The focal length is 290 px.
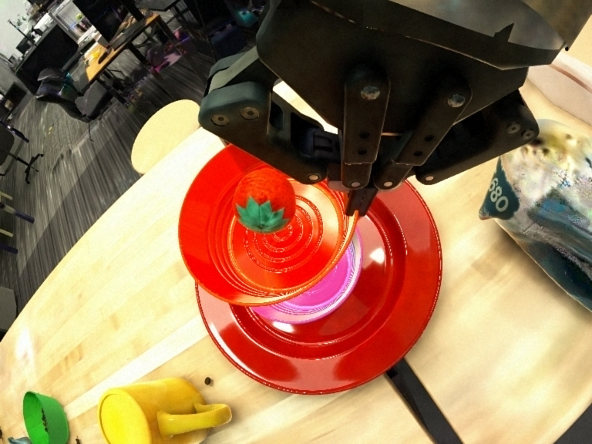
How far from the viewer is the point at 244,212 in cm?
18.6

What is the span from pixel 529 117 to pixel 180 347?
37.3cm

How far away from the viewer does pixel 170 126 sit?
38.12 inches

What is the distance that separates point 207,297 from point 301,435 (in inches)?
7.00

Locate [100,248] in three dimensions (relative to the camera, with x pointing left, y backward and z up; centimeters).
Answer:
(32.4, -40.8, -4.4)

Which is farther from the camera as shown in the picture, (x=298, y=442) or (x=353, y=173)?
(x=298, y=442)

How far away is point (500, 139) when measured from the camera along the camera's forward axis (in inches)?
3.47

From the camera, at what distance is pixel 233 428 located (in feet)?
0.849

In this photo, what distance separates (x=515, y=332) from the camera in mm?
215

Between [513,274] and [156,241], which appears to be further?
[156,241]

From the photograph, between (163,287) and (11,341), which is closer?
(163,287)

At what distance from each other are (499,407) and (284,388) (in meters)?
0.215

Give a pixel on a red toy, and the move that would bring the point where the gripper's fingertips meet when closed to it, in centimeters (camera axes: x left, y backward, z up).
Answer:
(262,189), offset (5.5, -1.3, 0.9)

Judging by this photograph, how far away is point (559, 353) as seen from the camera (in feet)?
0.620

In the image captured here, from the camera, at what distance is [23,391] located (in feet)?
1.199

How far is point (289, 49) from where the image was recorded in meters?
0.064

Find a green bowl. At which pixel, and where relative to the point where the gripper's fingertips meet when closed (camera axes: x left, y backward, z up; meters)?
(61, 435), offset (0.432, -0.113, -0.374)

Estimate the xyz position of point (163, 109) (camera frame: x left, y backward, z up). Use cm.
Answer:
(53.6, -103.3, 45.5)

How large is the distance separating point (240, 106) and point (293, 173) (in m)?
0.041
